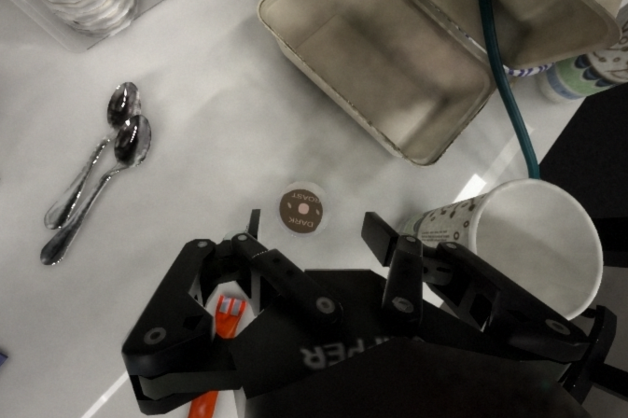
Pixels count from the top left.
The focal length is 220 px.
Measure the width of the coffee pod from the image. Use cm. Tell me briefly.
About 5.0 centimeters, judging by the image.

Which is closest to the camera between the metal utensil located at (139,136) and the coffee pod? Tell me briefly.
The closer one is the coffee pod.

What is the depth value of the metal spoon located at (57,215)? Use cm. Tell me briefly.
Looks like 22.0 centimeters.

